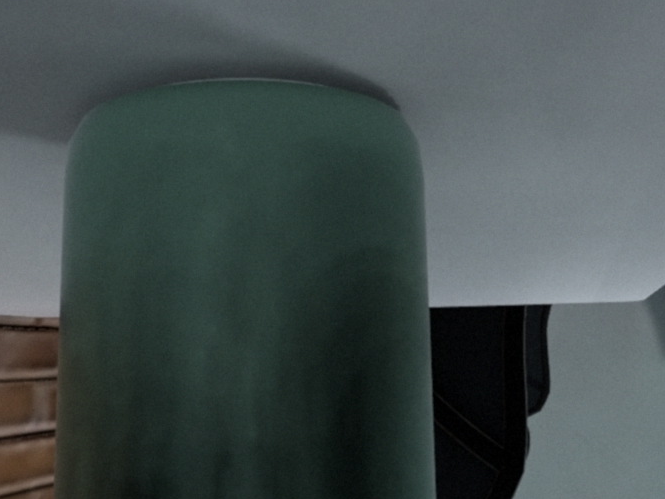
Q: For this image, determine the depth of point <339, 228>. Reply in plain English.
A: The range from the camera to point <339, 228> is 0.113 m.
Q: Between point <285, 305> and point <258, 443>, how far is it? Reply in plain English.
A: The direct distance between point <258, 443> and point <285, 305> works out to 0.019 m.
Q: distance between point <19, 383> and point <163, 182>? Reply in plain English.
A: The segment joining point <19, 383> and point <163, 182> has a length of 0.782 m.
Q: Along the camera's viewing axis, how much farther is point <19, 383> than point <323, 385>? Reply in plain English.
A: Point <19, 383> is more remote from the camera than point <323, 385> by 0.700 m.
Q: Along the viewing direction, how far away is point <258, 443>? Reply in plain English.
A: From the viewpoint of this photo, point <258, 443> is 0.105 m away.
Q: How far back from the lens is point <285, 305>? Reply in plain English.
A: Measured from the camera, point <285, 305> is 0.108 m away.
Q: So how far away from us is point <353, 150> in this picture? Reply in plain English.
A: In camera coordinates, point <353, 150> has a depth of 0.117 m.
